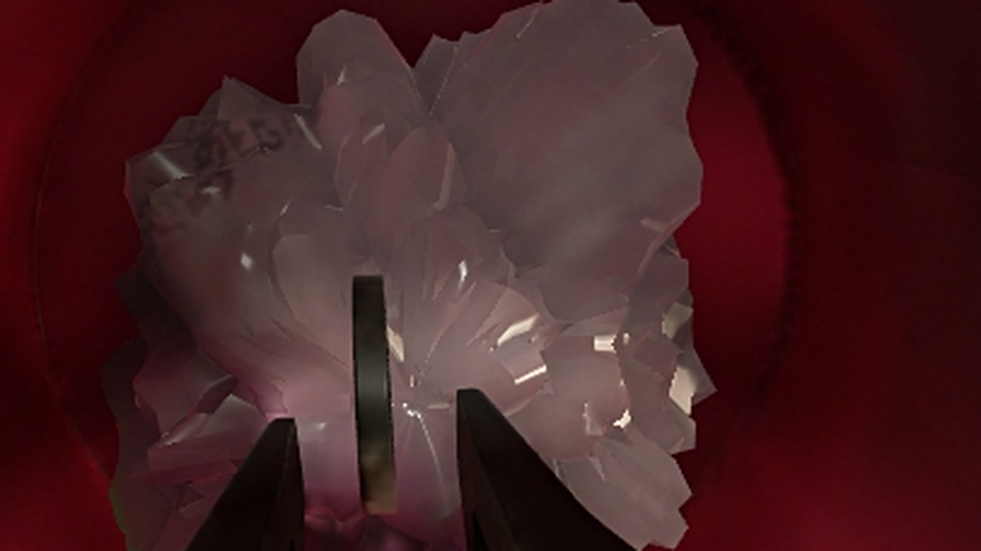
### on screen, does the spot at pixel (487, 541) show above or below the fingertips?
Below

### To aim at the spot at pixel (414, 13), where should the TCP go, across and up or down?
1.1 cm to the right / 3.1 cm up

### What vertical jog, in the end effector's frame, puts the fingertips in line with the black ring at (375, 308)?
1.1 cm up

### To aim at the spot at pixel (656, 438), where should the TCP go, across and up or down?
5.4 cm to the right / 3.6 cm down

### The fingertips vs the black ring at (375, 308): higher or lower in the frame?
Lower

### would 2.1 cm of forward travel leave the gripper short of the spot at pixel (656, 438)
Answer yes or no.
Yes

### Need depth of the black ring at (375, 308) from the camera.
Around 12.1 cm

